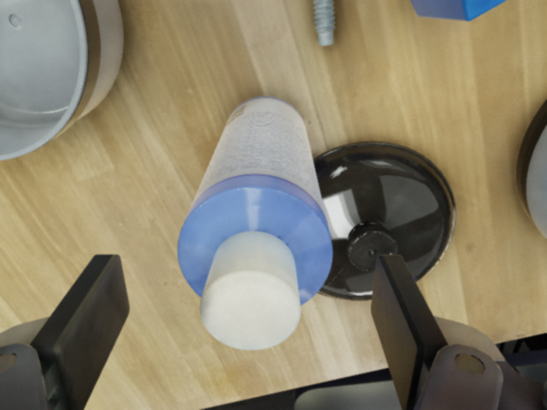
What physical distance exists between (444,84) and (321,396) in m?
0.276

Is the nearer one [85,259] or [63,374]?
[63,374]

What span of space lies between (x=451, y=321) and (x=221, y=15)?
0.198 meters

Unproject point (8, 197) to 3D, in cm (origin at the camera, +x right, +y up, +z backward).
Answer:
(-17.9, 0.5, -27.7)

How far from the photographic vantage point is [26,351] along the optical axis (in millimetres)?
80

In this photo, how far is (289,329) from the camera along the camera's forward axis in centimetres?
11.1

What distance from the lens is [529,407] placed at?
76 millimetres

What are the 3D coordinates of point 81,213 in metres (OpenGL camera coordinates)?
(-0.132, -0.006, -0.282)

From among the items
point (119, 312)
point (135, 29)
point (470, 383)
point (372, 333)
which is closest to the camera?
point (470, 383)

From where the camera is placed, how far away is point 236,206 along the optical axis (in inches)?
4.87

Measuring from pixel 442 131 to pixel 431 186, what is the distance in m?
0.035

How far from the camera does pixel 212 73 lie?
240 mm

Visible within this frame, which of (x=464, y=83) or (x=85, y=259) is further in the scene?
(x=85, y=259)

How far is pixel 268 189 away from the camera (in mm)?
122

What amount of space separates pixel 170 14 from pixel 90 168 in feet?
0.363

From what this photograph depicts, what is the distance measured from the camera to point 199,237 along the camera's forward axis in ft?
0.422

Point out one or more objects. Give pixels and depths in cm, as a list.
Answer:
- grey bolt (324, 7): 21.3 cm

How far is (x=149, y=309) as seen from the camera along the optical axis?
319mm
